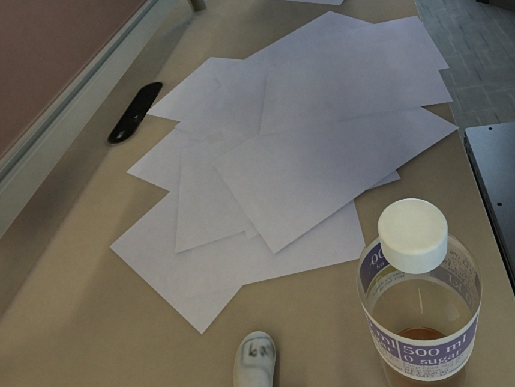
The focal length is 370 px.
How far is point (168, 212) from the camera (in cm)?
52.2
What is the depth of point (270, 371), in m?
0.311
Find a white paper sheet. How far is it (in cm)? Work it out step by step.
Pixel: (320, 92)
Edge pixels: (264, 98), (437, 67)
Span in the image = √((437 − 264)² + (98 − 67)²) = 176 px
True span ≈ 29.6 cm
Distance = focal length × true span ÷ span in the image = 370 × 29.6 ÷ 176 = 62.2 cm
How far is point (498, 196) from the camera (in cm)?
80.9
